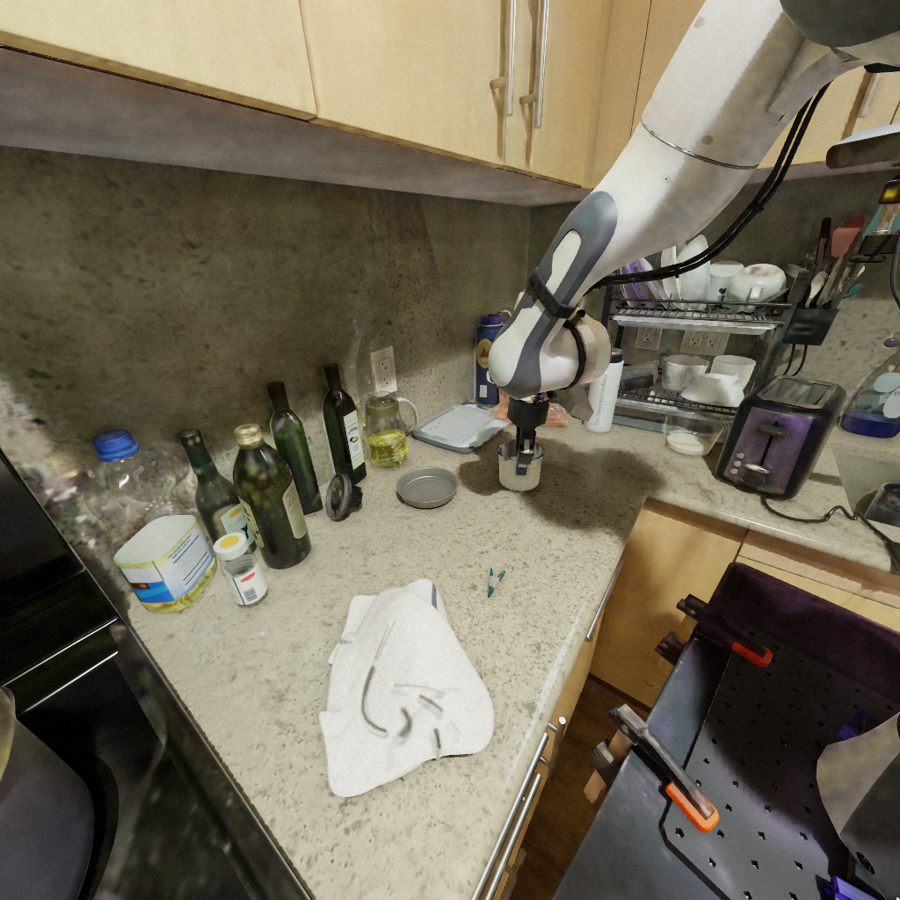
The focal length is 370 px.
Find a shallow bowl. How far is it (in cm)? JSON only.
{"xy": [426, 492], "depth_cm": 80.0}
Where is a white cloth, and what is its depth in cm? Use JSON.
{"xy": [413, 663], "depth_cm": 41.5}
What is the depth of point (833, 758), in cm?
33.5
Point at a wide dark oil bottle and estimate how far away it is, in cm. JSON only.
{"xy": [287, 542], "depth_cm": 60.5}
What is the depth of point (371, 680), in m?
0.430
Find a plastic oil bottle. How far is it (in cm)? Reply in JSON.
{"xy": [146, 555], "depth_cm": 50.0}
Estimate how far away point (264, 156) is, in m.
0.480
